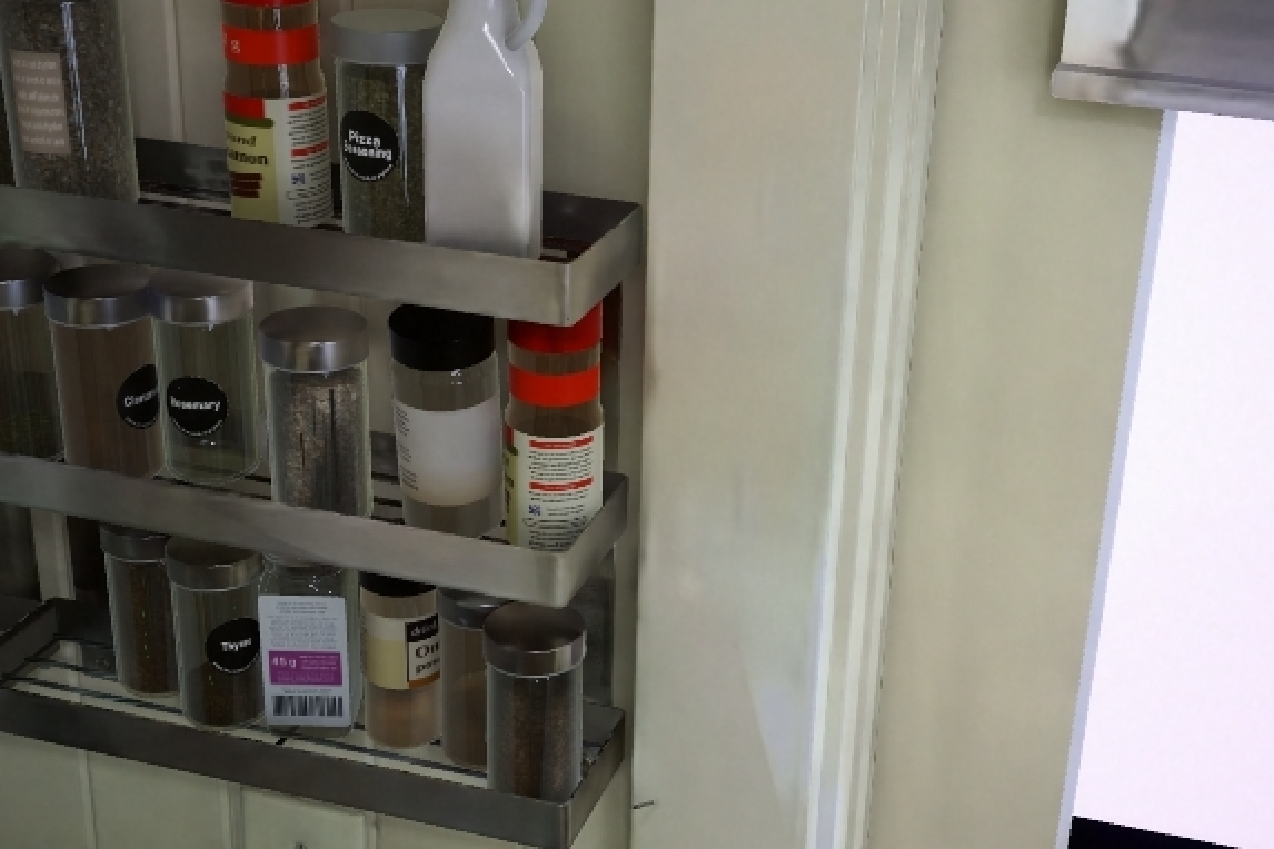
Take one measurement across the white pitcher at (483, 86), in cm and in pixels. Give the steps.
Physical span ≈ 4.7 cm
Edges: (422, 85), (542, 88)
Span in pixels = sqrt((542 - 422)^2 + (88 - 85)^2) = 120 px
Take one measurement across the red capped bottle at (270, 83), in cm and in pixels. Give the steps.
Physical span ≈ 4.0 cm
Edges: (222, 86), (324, 80)
Span in pixels = sqrt((324 - 222)^2 + (86 - 80)^2) = 102 px
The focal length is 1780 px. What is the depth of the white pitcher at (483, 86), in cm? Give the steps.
Depth = focal length * physical span / span in pixels = 1780 * 4.7 / 120 = 69.7 cm
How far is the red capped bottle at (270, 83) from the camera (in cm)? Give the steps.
Depth = focal length * physical span / span in pixels = 1780 * 4.0 / 102 = 69.8 cm
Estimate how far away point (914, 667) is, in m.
0.94
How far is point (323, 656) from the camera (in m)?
0.82
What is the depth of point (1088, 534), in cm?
88.3
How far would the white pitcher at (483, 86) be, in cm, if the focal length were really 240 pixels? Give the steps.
Depth = focal length * physical span / span in pixels = 240 * 4.7 / 120 = 9.4 cm
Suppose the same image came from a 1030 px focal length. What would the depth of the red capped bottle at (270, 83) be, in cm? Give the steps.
Depth = focal length * physical span / span in pixels = 1030 * 4.0 / 102 = 40.4 cm
